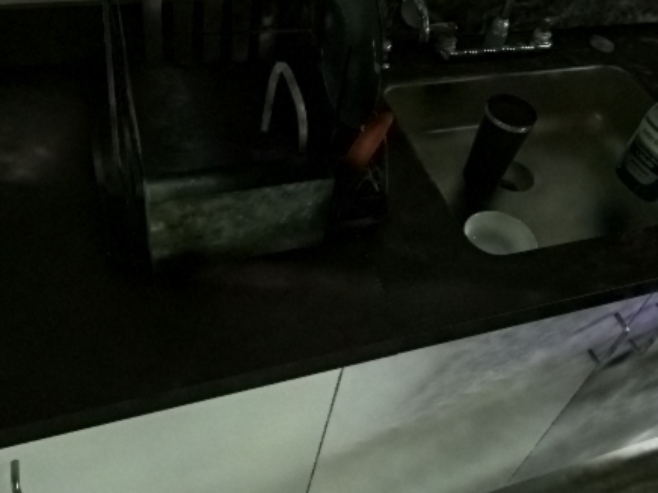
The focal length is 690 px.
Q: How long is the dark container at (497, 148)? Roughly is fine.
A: 17 cm.
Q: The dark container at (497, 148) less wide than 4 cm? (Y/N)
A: N.
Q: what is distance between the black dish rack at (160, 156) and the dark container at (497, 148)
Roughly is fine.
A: 55 cm.
